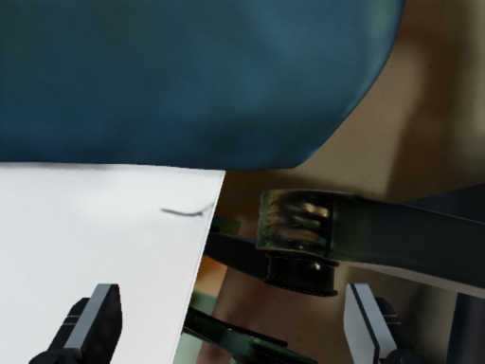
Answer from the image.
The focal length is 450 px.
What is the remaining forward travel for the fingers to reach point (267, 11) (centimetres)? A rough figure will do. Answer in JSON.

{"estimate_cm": 1}

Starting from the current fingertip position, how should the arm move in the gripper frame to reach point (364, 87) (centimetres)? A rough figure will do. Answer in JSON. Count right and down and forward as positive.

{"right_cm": 5, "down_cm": -8, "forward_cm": 4}

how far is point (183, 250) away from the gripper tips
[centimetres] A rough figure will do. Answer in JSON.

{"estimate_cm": 15}

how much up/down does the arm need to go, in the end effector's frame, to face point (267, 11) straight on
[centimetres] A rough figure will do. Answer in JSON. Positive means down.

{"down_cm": -10}

